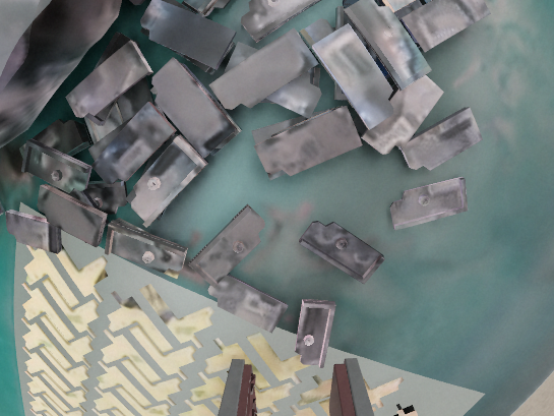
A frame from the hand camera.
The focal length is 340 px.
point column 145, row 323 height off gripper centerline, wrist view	1.4 centimeters up
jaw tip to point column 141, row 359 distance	5.1 centimeters
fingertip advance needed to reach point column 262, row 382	1.0 centimeters
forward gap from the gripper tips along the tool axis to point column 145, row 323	1.0 centimeters
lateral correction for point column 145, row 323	Left
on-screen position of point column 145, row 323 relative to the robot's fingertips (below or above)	Above
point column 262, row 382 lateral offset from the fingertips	1.0 centimeters to the left
